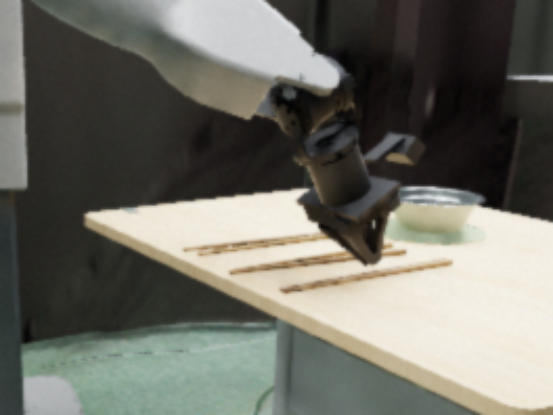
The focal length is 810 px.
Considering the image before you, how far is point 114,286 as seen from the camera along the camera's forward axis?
7.928ft

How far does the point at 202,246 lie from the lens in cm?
105.8

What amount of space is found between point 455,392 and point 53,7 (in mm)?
529

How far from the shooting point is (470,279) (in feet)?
3.23

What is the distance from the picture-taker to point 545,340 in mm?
797

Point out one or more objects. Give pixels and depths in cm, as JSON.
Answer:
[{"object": "steel bowl", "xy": [411, 214], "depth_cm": 116.6}]

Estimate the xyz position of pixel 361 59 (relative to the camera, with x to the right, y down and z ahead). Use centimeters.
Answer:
(25.2, -45.4, 267.0)

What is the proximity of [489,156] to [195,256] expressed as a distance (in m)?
1.64

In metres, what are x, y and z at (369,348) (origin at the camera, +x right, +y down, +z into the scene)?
(0.084, 0.131, 0.761)

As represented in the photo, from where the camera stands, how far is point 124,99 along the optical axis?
231.0 cm

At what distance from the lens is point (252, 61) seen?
0.81 m

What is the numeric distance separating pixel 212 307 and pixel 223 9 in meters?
1.83

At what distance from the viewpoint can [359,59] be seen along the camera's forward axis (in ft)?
8.76

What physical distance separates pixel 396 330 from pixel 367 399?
0.58 m

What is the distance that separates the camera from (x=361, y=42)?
2660 mm
